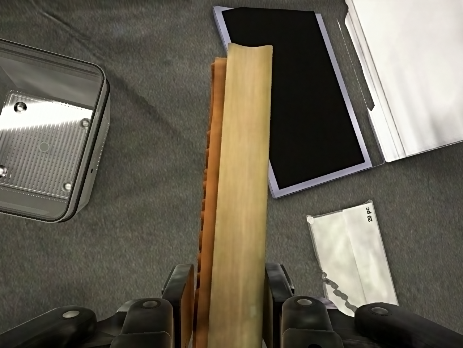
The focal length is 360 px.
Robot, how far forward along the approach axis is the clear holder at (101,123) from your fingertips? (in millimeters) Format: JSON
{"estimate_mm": 105}
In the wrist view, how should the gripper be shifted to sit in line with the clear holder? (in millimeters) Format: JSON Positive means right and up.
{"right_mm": -86, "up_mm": 73}
